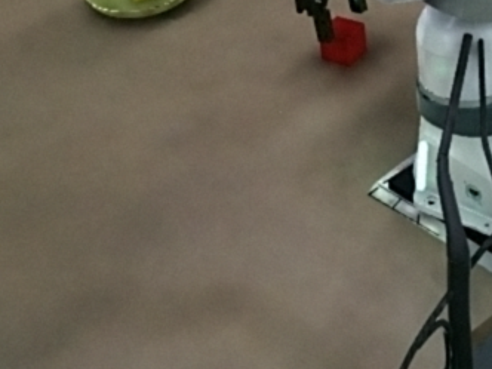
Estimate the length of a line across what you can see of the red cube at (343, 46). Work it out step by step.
True span ≈ 6.7 cm
Edge pixels: (339, 63), (350, 19)
Span in pixels = √((350 - 339)² + (63 - 19)²) = 45 px
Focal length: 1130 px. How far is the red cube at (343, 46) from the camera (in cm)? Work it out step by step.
Distance = focal length × true span / span in pixels = 1130 × 6.7 / 45 = 168.2 cm
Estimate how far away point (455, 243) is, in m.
1.051
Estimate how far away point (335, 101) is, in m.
1.574
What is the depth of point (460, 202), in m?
1.344
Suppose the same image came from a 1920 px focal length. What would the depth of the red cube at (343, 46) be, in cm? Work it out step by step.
Distance = focal length × true span / span in pixels = 1920 × 6.7 / 45 = 285.9 cm
